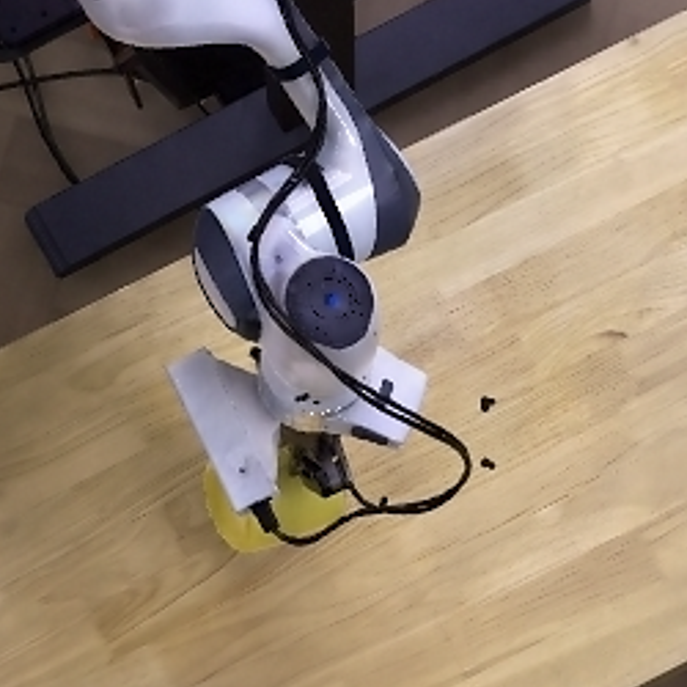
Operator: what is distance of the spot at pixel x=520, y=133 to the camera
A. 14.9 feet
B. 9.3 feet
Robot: A
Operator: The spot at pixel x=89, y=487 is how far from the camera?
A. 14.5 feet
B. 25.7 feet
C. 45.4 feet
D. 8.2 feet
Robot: A
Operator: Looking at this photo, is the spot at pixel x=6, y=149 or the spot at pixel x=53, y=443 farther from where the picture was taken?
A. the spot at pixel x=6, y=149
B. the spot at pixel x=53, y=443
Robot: A
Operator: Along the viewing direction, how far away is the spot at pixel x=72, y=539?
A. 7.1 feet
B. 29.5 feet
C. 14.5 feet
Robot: C
